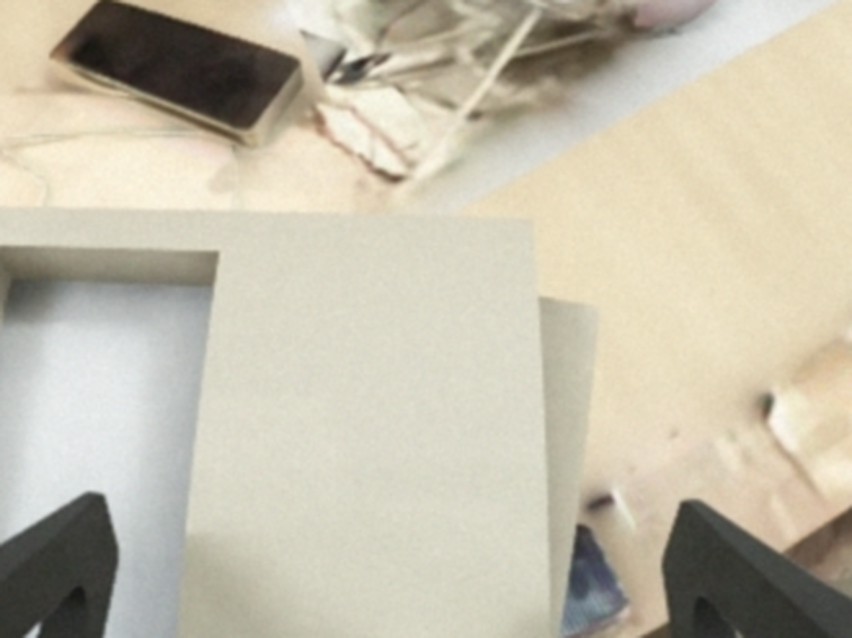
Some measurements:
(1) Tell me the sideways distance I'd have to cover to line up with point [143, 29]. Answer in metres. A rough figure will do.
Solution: Left: 0.17 metres.
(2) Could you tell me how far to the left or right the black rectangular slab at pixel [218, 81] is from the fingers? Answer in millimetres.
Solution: Left: 110 millimetres.
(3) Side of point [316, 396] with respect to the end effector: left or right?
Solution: Left.
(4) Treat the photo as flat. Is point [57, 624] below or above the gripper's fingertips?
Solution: Below.
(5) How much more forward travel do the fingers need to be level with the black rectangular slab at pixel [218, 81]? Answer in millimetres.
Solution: 374 millimetres.
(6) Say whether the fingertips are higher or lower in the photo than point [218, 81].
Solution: Lower.
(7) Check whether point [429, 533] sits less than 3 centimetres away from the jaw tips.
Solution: Yes.
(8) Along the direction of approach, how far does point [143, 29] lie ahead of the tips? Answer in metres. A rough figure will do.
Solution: 0.41 metres.
